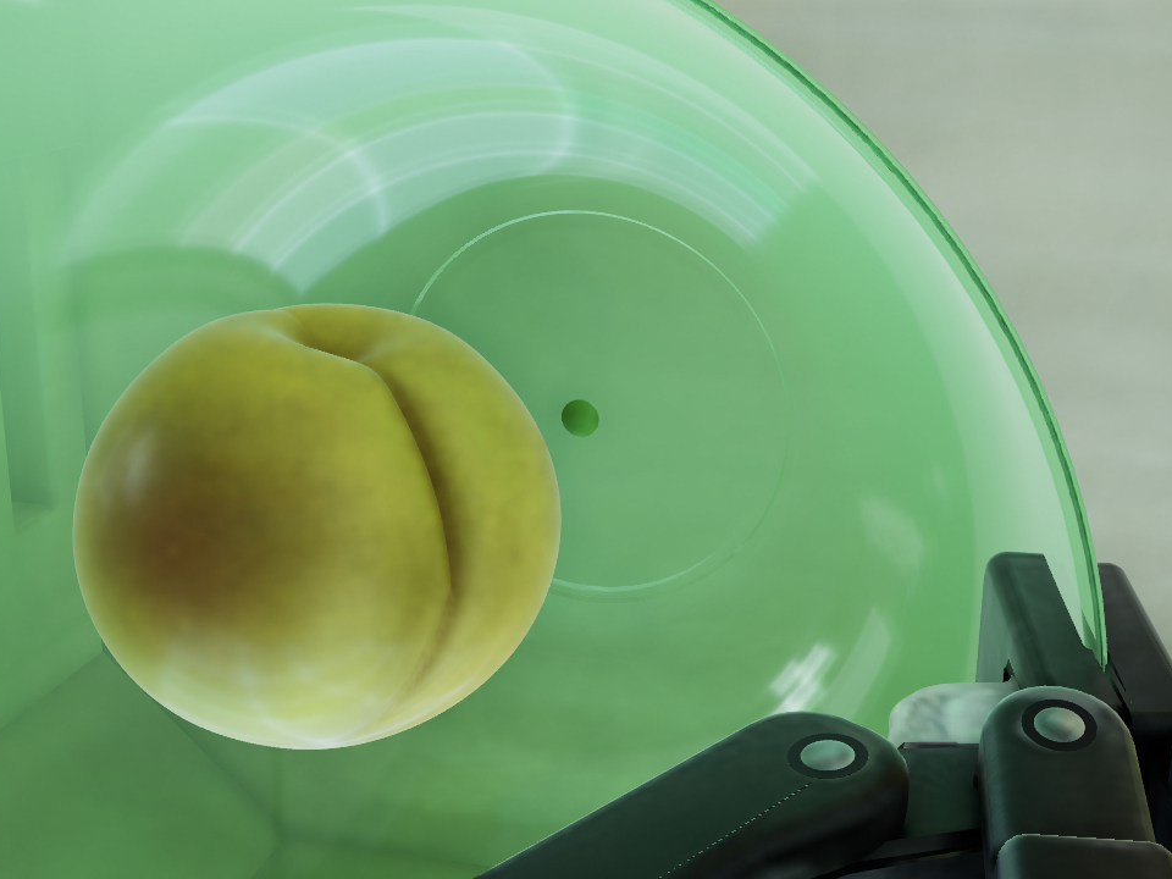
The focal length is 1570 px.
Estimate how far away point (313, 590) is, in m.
0.184
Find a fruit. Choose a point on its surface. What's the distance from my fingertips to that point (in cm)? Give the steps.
Where the fingertips would meet: at (1045, 642), depth ≈ 17.0 cm
Fruit: at (346, 576), depth ≈ 18.5 cm
Forward = object depth - fingertip depth = 18.5 - 17.0 = 1.5 cm
Right of the fingertips ≈ -8.0 cm
Down from the fingertips ≈ -0.6 cm
Total distance = √(forward² + right² + down²) = √(1.5² + (-8.0)² + (-0.6)²) = 8.2 cm
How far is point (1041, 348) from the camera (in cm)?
22.5
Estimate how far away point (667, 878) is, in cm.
10.3
